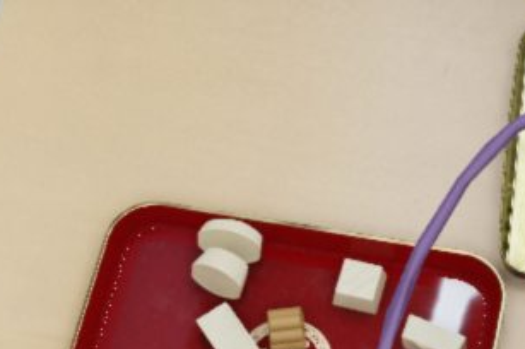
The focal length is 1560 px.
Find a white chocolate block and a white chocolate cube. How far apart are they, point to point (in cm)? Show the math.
White chocolate block: pixel (226, 344), depth ≈ 89.5 cm
White chocolate cube: pixel (365, 283), depth ≈ 90.2 cm
Difference across the image ≈ 8.7 cm
Depth difference = 90.2 - 89.5 = 0.7 cm
Straight-line distance = √(difference across the image² + depth difference²) = √(8.7² + 0.7²) = 8.7 cm
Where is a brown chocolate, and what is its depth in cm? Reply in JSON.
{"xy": [288, 325], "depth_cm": 89.1}
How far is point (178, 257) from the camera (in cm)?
93.5
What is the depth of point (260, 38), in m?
1.00
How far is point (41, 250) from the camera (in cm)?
94.7
